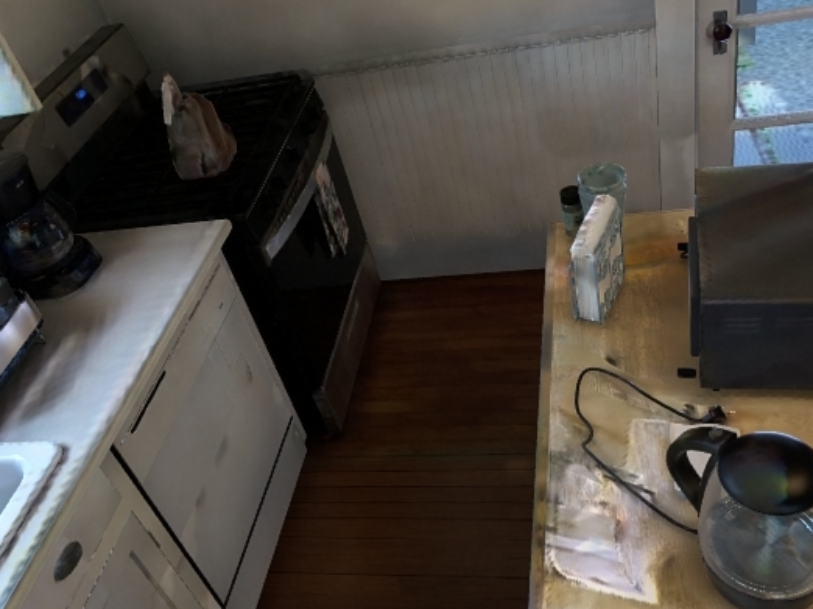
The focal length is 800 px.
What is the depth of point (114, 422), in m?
1.52
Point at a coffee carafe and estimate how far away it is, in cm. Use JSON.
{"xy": [28, 249], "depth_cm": 184.1}
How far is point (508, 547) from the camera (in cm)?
215.7
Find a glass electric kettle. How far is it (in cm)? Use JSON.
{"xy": [770, 497], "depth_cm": 86.8}
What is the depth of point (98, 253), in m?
1.99
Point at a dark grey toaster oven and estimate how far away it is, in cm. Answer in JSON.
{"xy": [785, 293], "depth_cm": 111.2}
